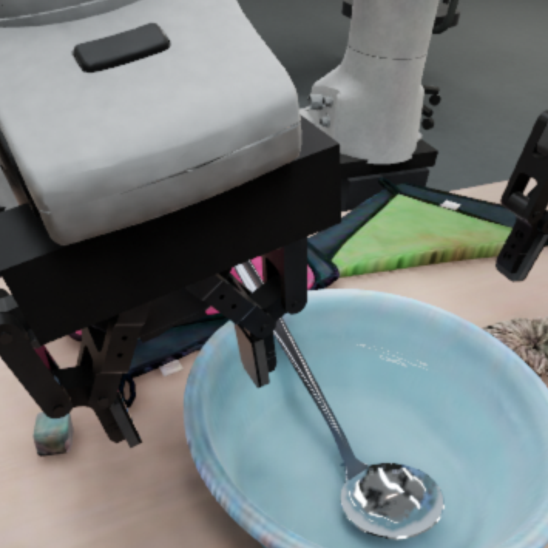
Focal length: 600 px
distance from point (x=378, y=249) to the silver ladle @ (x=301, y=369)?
283 mm
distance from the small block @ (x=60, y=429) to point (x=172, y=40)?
370 mm
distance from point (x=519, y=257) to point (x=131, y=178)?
325 mm
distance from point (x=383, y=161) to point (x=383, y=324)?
452 mm
